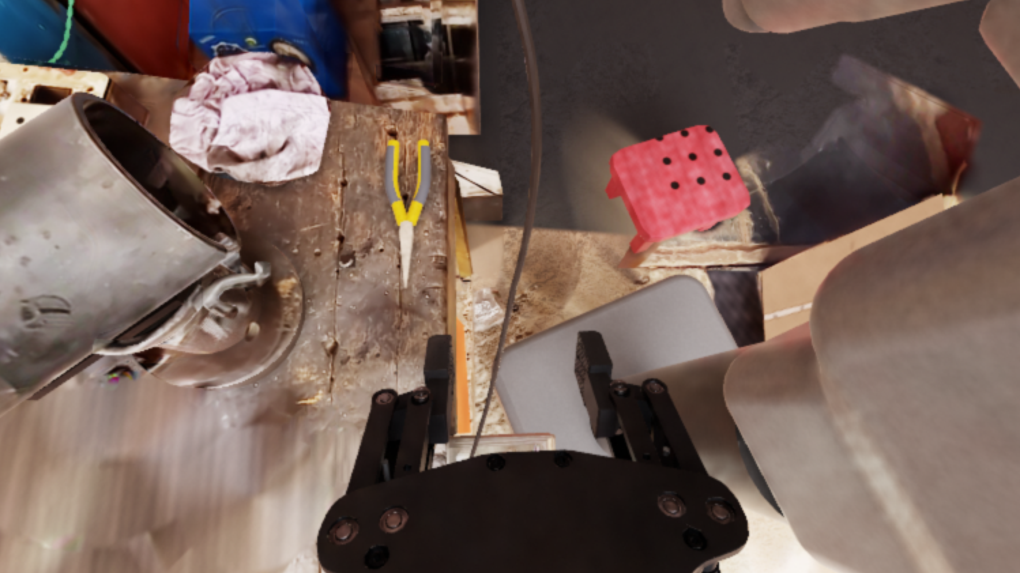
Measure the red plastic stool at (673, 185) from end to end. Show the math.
Actual size ≈ 30.6 cm
Edge pixels: (623, 202), (733, 165)
Apparent size = √((733 − 623)² + (202 − 165)²) = 116 px
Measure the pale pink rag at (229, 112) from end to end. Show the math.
Actual size ≈ 16.0 cm
Edge pixels: (173, 103), (326, 128)
Apparent size = √((326 − 173)² + (128 − 103)²) = 155 px
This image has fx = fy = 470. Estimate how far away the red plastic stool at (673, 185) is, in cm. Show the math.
Distance = focal length × actual size / apparent size = 470 × 30.6 / 116 = 124.0 cm
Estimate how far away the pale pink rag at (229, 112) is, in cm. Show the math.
Distance = focal length × actual size / apparent size = 470 × 16.0 / 155 = 48.5 cm
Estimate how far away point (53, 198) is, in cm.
22.5
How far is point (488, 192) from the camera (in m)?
1.17
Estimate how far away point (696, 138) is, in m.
1.22
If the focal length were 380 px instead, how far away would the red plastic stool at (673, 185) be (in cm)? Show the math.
Distance = focal length × actual size / apparent size = 380 × 30.6 / 116 = 100.2 cm
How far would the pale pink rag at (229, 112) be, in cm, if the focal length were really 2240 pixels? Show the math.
Distance = focal length × actual size / apparent size = 2240 × 16.0 / 155 = 231.2 cm
